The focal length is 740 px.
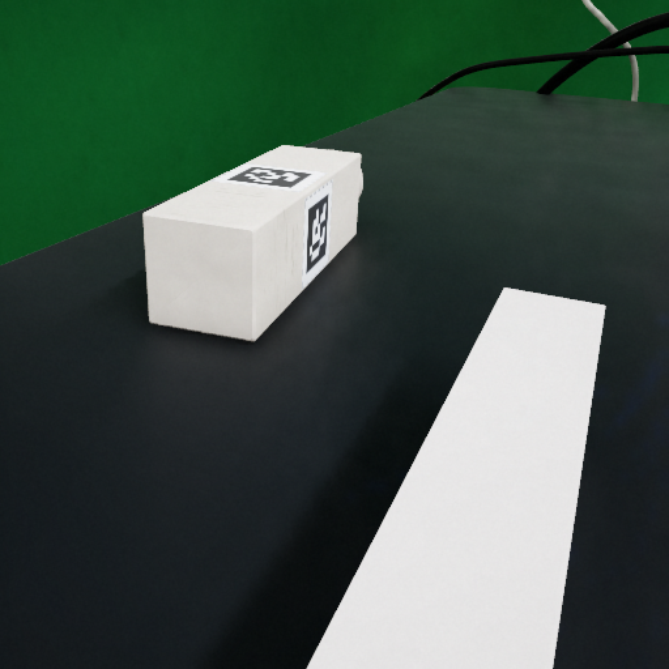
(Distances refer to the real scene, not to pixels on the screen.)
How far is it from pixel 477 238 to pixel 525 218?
40mm

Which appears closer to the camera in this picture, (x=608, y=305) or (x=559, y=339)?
(x=559, y=339)

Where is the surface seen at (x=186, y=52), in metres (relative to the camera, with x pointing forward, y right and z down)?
(1.192, -0.239, -0.454)

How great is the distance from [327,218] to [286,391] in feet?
0.267

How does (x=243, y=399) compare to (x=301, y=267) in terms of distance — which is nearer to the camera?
(x=243, y=399)

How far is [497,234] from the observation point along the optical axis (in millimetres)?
285

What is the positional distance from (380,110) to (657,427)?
1.039 meters

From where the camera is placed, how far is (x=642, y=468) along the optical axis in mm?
146

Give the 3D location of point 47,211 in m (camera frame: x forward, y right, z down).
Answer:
(1.343, -0.522, -0.225)

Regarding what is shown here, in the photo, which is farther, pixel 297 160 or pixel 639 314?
pixel 297 160

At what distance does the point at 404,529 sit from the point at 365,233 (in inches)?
8.15

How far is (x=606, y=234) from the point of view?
29.3 cm

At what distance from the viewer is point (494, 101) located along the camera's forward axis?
2.161 ft

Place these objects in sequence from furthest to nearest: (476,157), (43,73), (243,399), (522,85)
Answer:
(43,73) > (522,85) > (476,157) > (243,399)

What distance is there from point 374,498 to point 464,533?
0.054 meters

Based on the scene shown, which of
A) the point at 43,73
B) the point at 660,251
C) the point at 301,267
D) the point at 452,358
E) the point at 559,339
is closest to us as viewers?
the point at 559,339

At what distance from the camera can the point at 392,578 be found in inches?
2.88

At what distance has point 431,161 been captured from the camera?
1.329 ft

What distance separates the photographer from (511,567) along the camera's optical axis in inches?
2.96

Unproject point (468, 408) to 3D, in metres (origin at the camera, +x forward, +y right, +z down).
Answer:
(0.104, 0.019, 0.010)

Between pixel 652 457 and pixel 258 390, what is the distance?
0.276ft

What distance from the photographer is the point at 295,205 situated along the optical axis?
7.85 inches

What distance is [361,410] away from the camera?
16.0 cm
